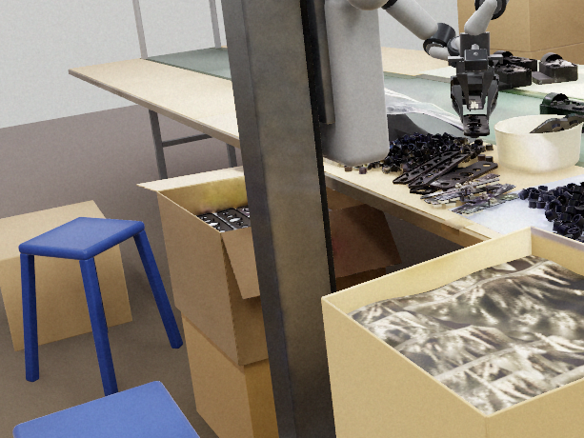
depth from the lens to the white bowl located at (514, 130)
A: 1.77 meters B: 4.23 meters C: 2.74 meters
A
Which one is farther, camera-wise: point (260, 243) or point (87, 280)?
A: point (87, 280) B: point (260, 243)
A
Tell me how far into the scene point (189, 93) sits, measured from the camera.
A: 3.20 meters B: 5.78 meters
A
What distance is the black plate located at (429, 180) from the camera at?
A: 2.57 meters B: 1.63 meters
B
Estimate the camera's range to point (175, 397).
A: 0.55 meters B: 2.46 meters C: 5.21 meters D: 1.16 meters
B
